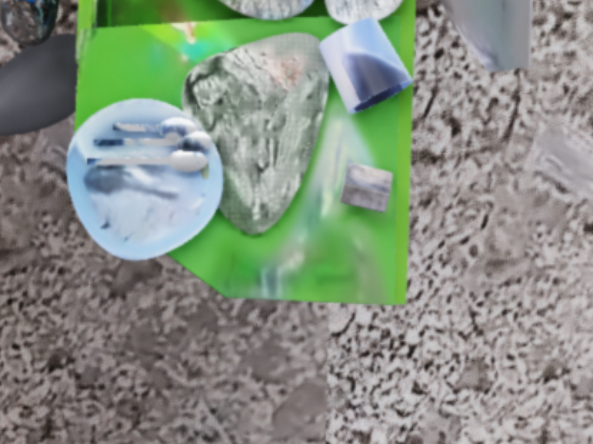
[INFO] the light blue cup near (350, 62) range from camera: 4.45 m
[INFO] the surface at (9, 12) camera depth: 4.83 m
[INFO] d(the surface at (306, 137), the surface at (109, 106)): 0.26 m
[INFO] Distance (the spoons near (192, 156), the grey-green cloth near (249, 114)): 0.09 m
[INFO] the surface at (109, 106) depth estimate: 4.49 m
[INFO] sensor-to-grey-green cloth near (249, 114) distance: 4.50 m
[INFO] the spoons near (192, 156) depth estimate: 4.49 m
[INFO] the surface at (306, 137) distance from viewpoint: 4.51 m
